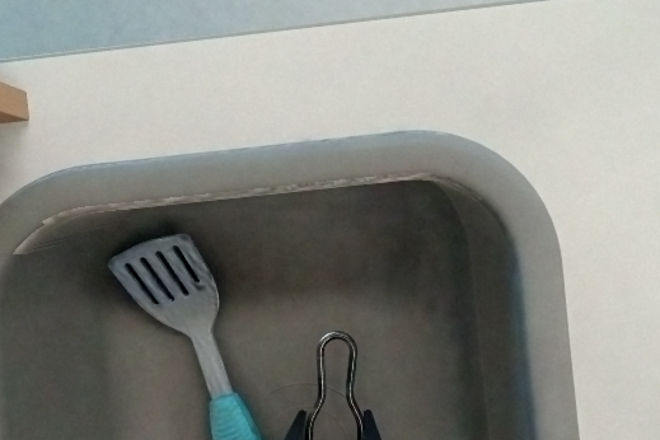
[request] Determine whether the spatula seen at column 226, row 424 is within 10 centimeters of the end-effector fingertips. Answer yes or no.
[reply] Yes
